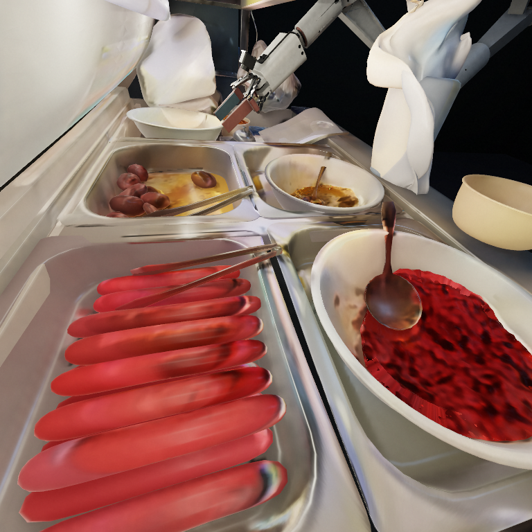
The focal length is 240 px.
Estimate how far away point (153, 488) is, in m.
0.171
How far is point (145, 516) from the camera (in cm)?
15.5
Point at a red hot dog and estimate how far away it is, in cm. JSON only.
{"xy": [172, 339], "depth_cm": 22.6}
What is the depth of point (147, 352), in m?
0.221
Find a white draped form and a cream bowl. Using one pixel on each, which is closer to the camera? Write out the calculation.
White draped form: at (413, 41), depth ≈ 37.2 cm
Cream bowl: at (510, 212), depth ≈ 28.3 cm
Depths: 28.3 < 37.2
Answer: cream bowl
